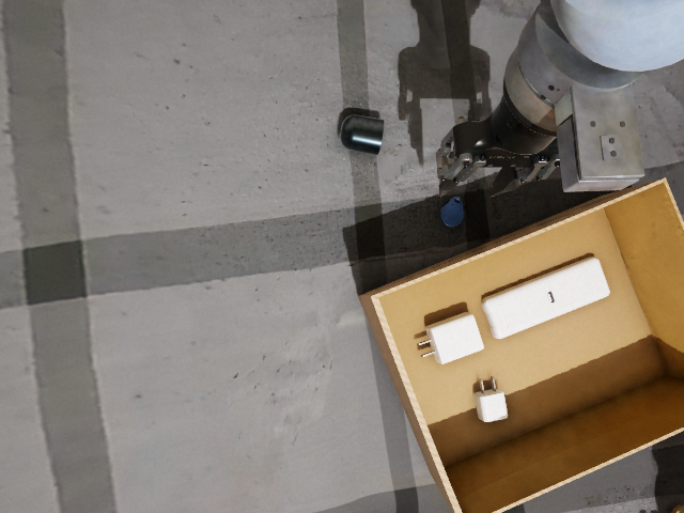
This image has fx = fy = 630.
(1) What's the z-distance of the small white charger plug at column 485, row 404 from the camera?
Solution: Roughly 0.653 m from the viewpoint.
(2) At what distance from the camera does the blue key fob at column 452, row 208 appear?
Solution: It's roughly 0.677 m from the lens.
(3) Estimate how far from the lens the large white charger plug at column 457, row 338 is.
Solution: Its depth is about 0.649 m.
(4) Distance, the white rectangular block at column 524, row 309 to the surface at column 125, row 129?
Solution: I'd say 0.450 m.
